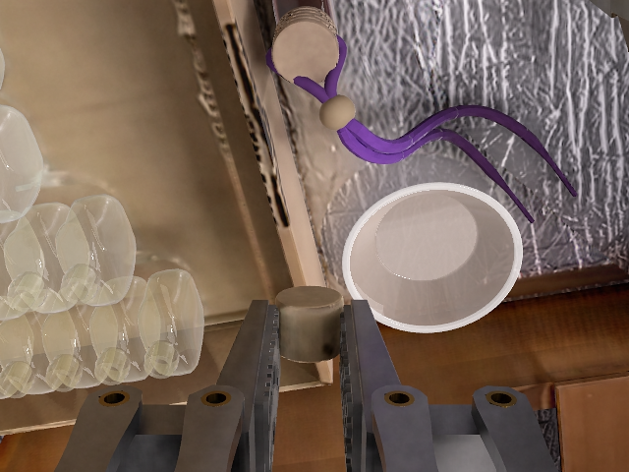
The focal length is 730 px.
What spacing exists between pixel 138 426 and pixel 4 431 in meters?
0.181

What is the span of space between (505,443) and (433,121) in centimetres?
13.7

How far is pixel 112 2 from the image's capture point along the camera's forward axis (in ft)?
0.820

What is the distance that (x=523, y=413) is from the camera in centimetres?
13.9

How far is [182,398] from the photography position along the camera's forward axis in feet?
0.935

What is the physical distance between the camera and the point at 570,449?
28.5 centimetres

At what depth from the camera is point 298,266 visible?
24.9cm

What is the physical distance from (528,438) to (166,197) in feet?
0.632

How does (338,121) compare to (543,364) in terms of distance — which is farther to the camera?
(543,364)

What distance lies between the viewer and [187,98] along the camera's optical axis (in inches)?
10.55

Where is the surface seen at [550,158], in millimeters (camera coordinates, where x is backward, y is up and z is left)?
(-279, 29, -90)

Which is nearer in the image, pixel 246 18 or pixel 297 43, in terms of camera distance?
pixel 297 43

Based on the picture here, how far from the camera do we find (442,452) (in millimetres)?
142

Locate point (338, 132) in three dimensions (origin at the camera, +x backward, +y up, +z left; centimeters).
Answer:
(-20.9, 3.0, -0.7)

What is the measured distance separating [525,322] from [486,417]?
0.571ft

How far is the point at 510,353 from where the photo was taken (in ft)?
0.948

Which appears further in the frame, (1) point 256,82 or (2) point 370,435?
(1) point 256,82
